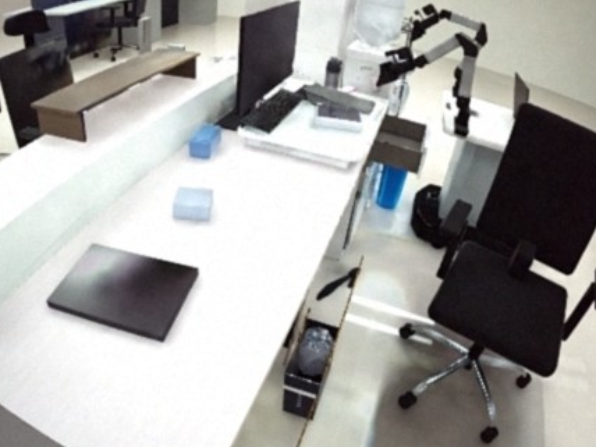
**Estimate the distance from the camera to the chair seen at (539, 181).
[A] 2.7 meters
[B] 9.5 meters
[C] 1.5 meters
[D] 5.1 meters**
C

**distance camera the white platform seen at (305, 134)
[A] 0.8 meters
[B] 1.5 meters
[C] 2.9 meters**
B

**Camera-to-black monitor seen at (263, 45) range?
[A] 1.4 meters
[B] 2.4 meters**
A

